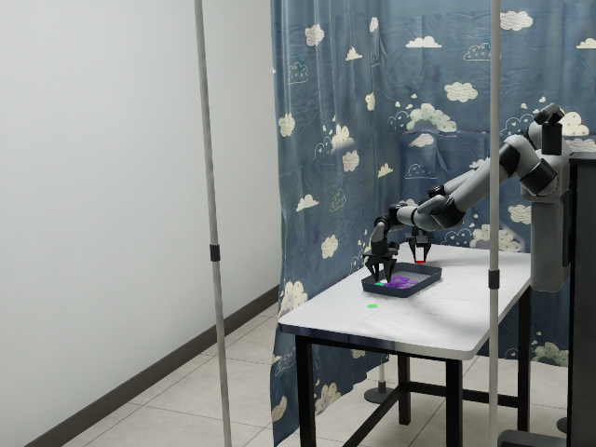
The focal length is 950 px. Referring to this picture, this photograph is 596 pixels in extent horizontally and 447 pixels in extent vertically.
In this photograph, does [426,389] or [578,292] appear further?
[426,389]

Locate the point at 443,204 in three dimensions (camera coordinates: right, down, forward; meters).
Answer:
(0.418, -0.055, 2.735)

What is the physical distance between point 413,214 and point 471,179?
0.23 metres

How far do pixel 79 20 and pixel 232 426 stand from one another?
1740 millimetres

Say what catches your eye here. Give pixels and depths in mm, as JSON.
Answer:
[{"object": "dark grey storage tray", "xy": [368, 284], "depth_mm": 3138}]

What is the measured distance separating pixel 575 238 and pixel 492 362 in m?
0.59

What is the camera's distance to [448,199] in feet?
8.98

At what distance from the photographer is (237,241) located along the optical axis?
498.9 cm

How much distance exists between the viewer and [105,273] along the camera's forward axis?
13.137 ft

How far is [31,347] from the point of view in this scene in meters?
3.62

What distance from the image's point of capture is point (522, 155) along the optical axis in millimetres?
2709

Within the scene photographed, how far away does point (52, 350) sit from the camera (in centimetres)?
373.4

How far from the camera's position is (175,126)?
4.40 m

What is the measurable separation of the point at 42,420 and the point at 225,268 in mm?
1451

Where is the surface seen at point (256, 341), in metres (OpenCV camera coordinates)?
(-0.211, 0.599, 4.840)

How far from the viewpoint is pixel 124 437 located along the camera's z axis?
12.658 feet

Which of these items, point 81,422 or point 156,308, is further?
point 156,308

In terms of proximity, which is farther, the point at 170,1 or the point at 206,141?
the point at 170,1
